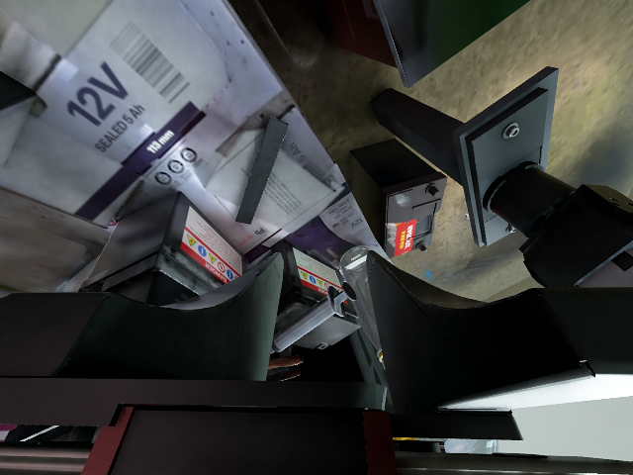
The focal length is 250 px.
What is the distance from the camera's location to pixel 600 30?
57.8 cm

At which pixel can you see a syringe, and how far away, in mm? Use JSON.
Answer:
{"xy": [316, 311], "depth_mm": 229}

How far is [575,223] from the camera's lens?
0.675ft

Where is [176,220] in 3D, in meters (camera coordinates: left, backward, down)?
(0.111, -0.195, -0.014)

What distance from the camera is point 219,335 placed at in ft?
0.230

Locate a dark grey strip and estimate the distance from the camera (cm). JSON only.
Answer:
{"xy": [251, 205], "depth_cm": 24.2}

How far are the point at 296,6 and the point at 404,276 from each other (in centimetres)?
52.2

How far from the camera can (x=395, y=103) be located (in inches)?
19.33

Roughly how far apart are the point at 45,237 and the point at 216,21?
23.3 cm

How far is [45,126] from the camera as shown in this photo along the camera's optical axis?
16.7 centimetres

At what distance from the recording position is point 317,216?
0.920 feet

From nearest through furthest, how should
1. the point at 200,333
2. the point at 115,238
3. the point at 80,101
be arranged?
the point at 200,333, the point at 80,101, the point at 115,238

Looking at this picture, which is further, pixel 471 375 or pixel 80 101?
pixel 80 101

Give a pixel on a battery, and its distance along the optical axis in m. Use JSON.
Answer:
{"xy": [149, 234], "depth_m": 0.186}

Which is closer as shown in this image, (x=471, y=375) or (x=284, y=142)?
(x=471, y=375)

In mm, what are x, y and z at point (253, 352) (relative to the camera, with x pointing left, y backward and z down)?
(25, -99, 47)

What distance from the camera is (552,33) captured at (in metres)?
0.554

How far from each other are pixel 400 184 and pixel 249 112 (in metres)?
0.363

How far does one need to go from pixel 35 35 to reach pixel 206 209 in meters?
0.142

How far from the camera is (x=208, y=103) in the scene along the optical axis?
18.2 centimetres
